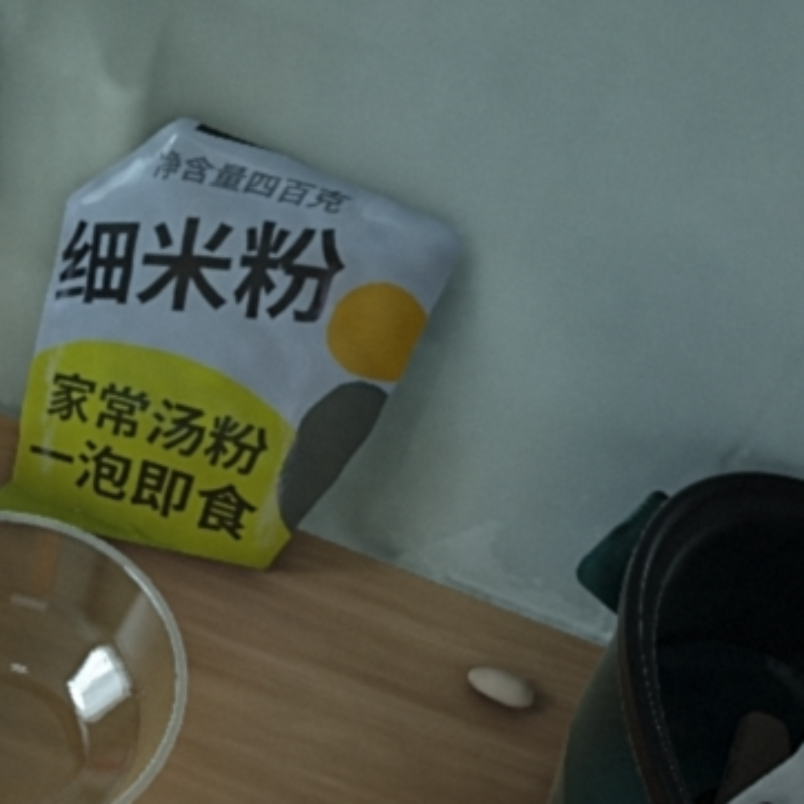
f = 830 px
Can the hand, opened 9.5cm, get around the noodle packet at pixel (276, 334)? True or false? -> False.
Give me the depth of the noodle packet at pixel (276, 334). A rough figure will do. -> 28cm.
